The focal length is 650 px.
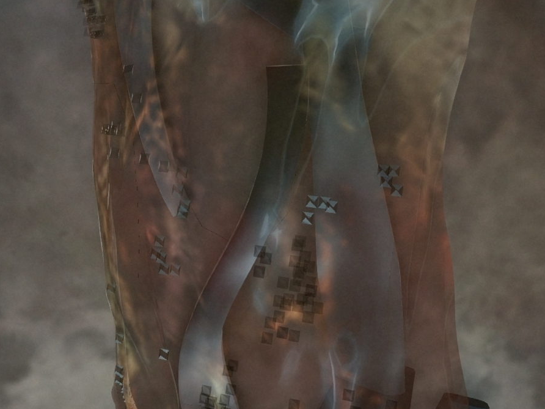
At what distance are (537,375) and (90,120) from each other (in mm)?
105

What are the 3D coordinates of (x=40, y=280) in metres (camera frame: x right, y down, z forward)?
(-0.047, 0.015, 0.132)

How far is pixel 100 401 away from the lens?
0.460ft

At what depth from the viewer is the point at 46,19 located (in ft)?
0.383

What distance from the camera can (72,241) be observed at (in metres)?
0.129

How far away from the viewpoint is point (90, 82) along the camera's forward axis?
0.120 meters

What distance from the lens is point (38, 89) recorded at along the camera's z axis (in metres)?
0.120

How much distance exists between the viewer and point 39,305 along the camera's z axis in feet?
0.438

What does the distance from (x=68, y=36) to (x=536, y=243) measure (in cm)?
9.7

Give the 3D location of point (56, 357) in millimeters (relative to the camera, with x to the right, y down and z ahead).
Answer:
(-45, 32, 137)

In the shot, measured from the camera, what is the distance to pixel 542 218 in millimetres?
127

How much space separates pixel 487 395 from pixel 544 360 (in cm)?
1.4

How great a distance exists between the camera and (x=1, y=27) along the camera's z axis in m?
0.117

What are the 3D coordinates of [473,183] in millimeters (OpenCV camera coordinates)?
(39, -4, 125)

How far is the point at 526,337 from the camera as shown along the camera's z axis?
135 millimetres

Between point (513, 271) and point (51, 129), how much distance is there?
0.094 meters

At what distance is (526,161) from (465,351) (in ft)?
0.137

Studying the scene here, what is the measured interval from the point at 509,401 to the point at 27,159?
0.365 feet
